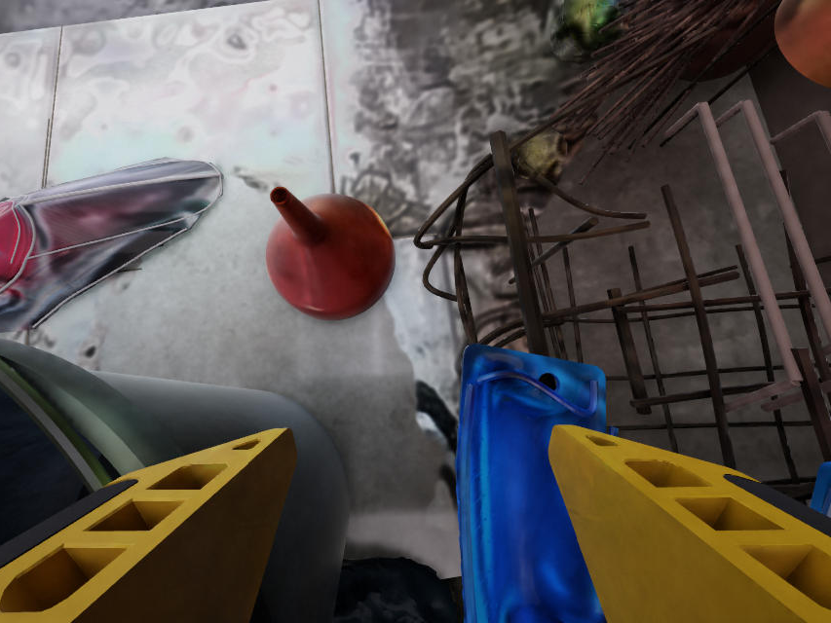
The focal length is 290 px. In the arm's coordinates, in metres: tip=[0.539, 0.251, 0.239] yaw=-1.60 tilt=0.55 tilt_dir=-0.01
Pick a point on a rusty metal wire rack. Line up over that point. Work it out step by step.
Rusty metal wire rack: at (812, 394)
Going straight down, the gripper lands at: (418, 375)
Error right in the picture ≈ 0.173 m
Error up in the picture ≈ 0.005 m (measured in the arm's xy plane; from this camera angle, the point appears below the landing spot)
Picture right, in the arm's axes = (cos(yaw), sin(yaw)) = (cos(-1.60), sin(-1.60)) = (-0.029, -1.000)
Picture up, in the arm's axes = (-sin(yaw), cos(yaw)) = (1.000, -0.029)
Move = error right · picture right + error up · picture up = 0.173 · (-0.029, -1.000) + 0.005 · (1.000, -0.029) = (0.000, -0.173) m
Goal = tip + move = (0.539, 0.251) + (0.000, -0.173) = (0.539, 0.078) m
Distance to move = √(0.000² + (-0.173)²) = 0.173 m
Already lined up (within 0.02 m)? 0.173 ≥ 0.02, so no
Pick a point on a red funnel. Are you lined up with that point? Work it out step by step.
Red funnel: at (327, 249)
Going straight down, the gripper lands at: (418, 375)
Error right in the picture ≈ -0.087 m
Error up in the picture ≈ 0.129 m
Picture right, in the arm's axes = (cos(yaw), sin(yaw)) = (cos(-1.60), sin(-1.60)) = (-0.029, -1.000)
Picture up, in the arm's axes = (-sin(yaw), cos(yaw)) = (1.000, -0.029)
Move = error right · picture right + error up · picture up = -0.087 · (-0.029, -1.000) + 0.129 · (1.000, -0.029) = (0.132, 0.083) m
Goal = tip + move = (0.539, 0.251) + (0.132, 0.083) = (0.671, 0.334) m
Distance to move = √(0.132² + 0.083²) = 0.156 m
Lined up (within 0.02 m)? 0.156 ≥ 0.02, so no
